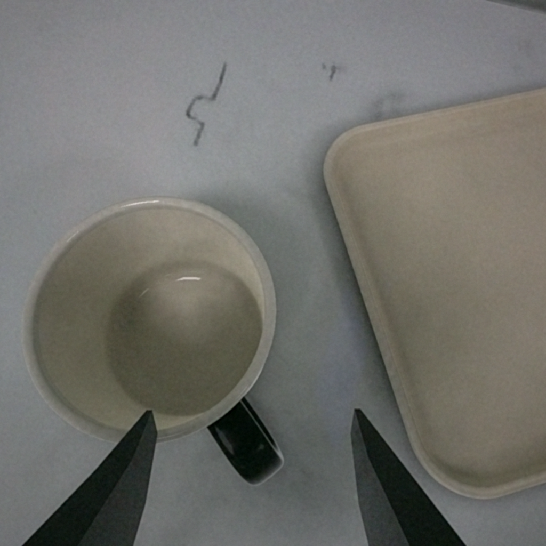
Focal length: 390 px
claw alignment to the surface at (106, 3) = 121 millimeters to the left, then 104 millimeters up.
camera-to-cream mug at (110, 288) distance = 202 millimeters.
lateral correction for the surface at (383, 202) = Right.
gripper approach distance the surface at (106, 3) = 294 millimeters.
fingertips → the surface at (526, 280) = 213 millimeters.
lateral move to align with the cream mug at (110, 288) = 79 millimeters to the left.
